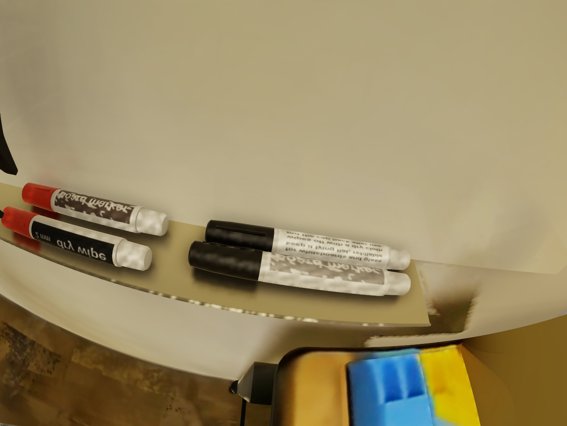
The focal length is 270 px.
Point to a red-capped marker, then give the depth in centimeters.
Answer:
(69,200), 14.3 centimeters

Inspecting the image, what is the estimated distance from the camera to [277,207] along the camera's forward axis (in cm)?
15.8

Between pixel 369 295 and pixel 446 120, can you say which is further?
pixel 369 295

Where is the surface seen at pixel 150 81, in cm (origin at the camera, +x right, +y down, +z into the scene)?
(-6.4, -6.3, 10.6)

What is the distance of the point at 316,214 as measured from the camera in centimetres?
16.1

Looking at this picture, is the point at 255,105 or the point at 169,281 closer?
the point at 255,105

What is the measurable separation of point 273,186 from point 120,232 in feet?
0.358

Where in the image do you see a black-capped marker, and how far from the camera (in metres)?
(301, 272), 0.144 metres

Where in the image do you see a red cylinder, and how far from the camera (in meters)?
[38,195], 0.139 meters

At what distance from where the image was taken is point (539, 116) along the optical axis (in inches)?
3.73

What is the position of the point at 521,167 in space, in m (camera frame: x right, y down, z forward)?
(0.153, -0.029, 0.120)

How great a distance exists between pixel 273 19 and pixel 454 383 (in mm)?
298

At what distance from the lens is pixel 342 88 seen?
10.6 centimetres

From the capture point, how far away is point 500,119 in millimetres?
103

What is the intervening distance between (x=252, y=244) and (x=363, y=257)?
70mm

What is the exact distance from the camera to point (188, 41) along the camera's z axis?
0.093 m

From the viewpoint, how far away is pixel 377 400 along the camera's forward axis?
6.40 inches

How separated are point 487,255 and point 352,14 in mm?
215

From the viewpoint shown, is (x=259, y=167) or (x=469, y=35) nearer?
(x=469, y=35)

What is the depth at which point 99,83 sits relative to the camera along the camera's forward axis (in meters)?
0.104
